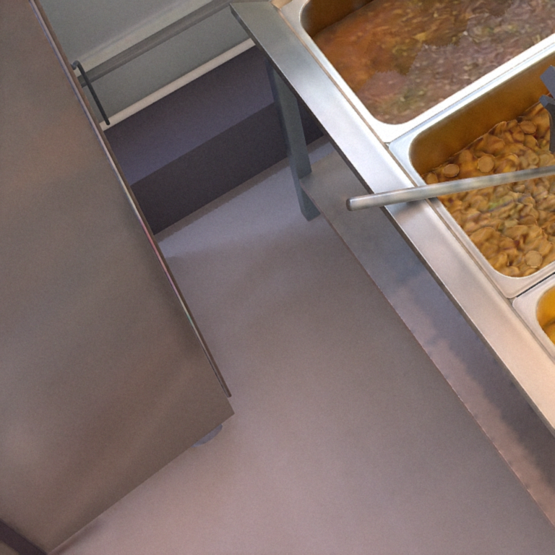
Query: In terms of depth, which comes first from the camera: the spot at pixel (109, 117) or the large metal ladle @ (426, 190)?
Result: I'd say the large metal ladle @ (426, 190).
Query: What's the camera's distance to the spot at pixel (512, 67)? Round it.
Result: Somewhere near 2.1m.
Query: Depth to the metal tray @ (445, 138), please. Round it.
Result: I'd estimate 2.1m.
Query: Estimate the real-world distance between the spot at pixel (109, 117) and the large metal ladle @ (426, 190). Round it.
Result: Close to 1.0m.
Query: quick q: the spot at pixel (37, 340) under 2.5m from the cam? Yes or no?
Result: Yes.
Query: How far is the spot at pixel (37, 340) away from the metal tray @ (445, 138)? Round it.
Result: About 0.7m apart.
